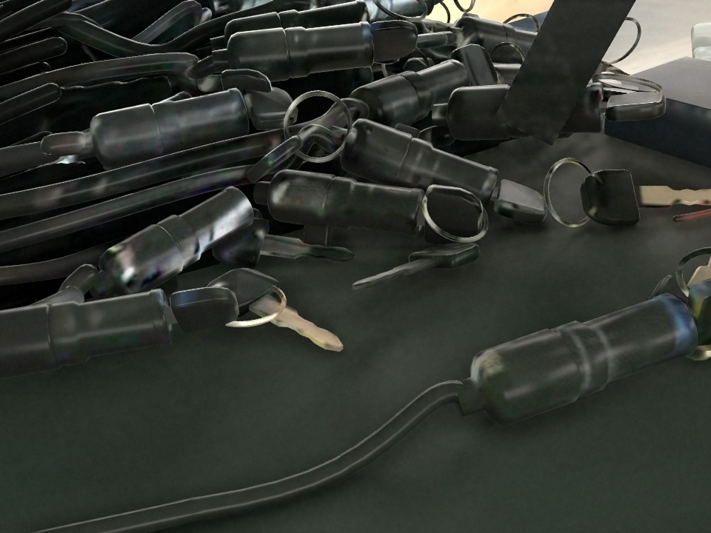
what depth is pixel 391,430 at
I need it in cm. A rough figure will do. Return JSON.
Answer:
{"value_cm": 21}
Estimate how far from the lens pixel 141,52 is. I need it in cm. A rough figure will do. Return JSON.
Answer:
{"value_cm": 35}
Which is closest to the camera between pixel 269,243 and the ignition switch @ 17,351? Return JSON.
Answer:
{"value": "ignition switch @ 17,351"}
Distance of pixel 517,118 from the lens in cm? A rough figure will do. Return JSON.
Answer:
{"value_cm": 31}
